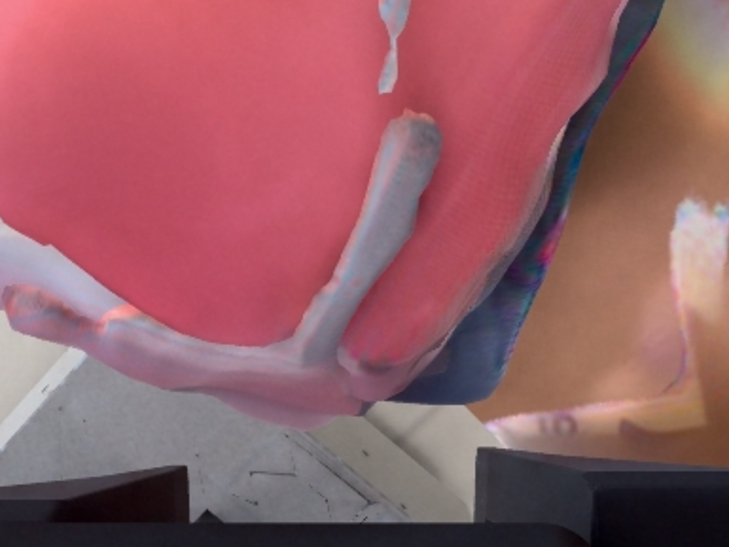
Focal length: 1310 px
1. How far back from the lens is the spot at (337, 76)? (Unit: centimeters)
It's 27.9 centimeters away.
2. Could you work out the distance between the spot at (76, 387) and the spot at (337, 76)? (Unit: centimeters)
Close to 100.5 centimeters.
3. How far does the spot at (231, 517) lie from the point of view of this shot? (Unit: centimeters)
Roughly 128.1 centimeters.
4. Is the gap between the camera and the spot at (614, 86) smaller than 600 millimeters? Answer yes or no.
yes
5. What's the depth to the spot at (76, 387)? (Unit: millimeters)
The camera is 1236 millimeters from the spot at (76, 387).
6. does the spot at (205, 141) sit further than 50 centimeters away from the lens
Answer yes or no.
no
